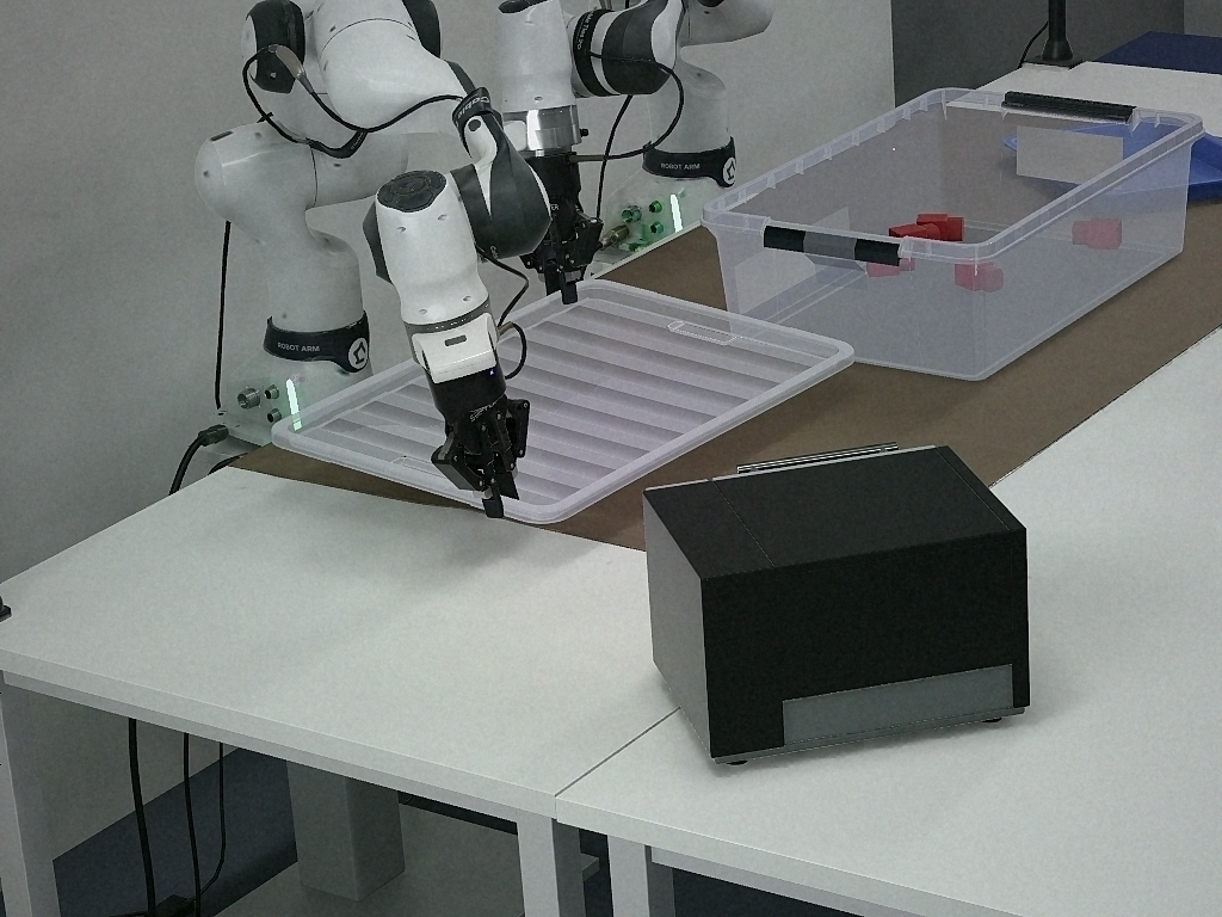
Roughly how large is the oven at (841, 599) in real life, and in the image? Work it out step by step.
Real span ≈ 35.1 cm
Opposite edges: (651, 627), (1027, 572)
Apparent span = √((1027 − 651)² + (627 − 572)²) = 380 px
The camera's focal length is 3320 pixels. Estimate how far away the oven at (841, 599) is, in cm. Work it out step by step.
Distance = focal length × real span ÷ apparent span = 3320 × 35.1 ÷ 380 = 306.7 cm
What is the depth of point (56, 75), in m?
4.232
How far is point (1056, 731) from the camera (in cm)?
293.8
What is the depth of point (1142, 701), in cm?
298.1
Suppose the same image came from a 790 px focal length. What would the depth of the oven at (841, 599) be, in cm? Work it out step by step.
Distance = focal length × real span ÷ apparent span = 790 × 35.1 ÷ 380 = 73.0 cm
